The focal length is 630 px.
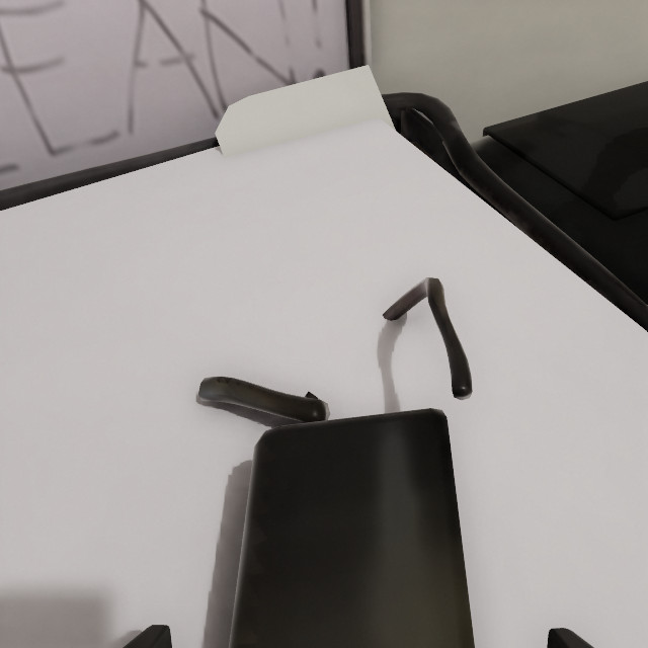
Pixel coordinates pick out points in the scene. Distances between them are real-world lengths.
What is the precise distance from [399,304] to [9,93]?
18.7 cm

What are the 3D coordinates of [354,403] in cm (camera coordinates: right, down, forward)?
(0.8, 2.2, 17.2)

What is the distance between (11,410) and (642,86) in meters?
0.342

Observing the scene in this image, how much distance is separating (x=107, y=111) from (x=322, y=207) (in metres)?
0.115

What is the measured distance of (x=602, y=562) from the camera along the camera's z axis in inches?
5.52

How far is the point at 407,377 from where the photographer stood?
0.178 meters

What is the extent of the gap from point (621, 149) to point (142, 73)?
0.716 ft

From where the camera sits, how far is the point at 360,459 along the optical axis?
125 mm

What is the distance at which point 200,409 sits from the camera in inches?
6.77

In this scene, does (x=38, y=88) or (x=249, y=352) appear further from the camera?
(x=38, y=88)

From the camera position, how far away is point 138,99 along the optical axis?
0.278 metres

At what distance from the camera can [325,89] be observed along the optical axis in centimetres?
27.5

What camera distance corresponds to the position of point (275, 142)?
0.869 feet

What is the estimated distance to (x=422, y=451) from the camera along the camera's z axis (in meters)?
0.126

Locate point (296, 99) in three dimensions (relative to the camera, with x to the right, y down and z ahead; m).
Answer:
(-0.012, -0.097, 0.271)

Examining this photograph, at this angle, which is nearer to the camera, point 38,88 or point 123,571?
point 123,571

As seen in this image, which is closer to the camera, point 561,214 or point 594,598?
point 594,598
